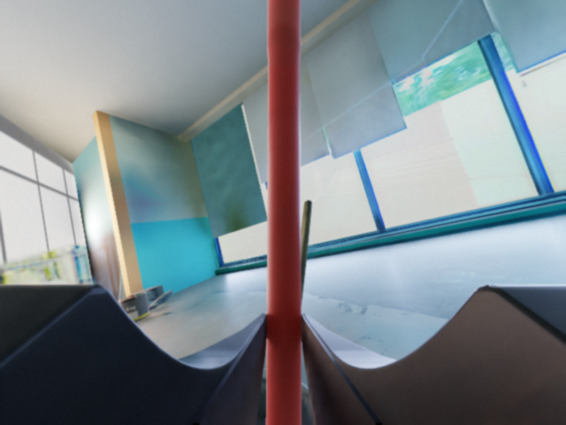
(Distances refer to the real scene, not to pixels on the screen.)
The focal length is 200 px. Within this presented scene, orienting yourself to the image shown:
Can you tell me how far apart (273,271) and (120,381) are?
9.5cm

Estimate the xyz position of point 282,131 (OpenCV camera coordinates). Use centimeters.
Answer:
(0.0, -4.7, 11.3)

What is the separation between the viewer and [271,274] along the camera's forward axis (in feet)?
0.362

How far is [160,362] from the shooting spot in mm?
21

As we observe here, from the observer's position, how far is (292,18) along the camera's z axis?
0.118 m

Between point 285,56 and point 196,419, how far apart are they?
0.496ft

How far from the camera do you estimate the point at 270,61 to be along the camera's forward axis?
0.120 meters

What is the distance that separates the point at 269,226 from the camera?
114mm

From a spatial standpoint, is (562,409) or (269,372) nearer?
(562,409)

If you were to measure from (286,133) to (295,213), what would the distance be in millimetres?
47

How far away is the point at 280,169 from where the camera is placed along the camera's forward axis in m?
0.111

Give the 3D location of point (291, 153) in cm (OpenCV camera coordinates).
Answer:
(0.5, -3.4, 11.3)

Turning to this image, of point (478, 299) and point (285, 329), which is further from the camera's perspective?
point (285, 329)

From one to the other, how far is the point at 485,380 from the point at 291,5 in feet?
0.564

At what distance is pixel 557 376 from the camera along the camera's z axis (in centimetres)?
1.1

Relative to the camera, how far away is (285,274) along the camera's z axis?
0.108 meters

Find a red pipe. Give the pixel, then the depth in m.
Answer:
(285,392), 0.104 m

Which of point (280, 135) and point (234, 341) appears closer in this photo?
point (234, 341)
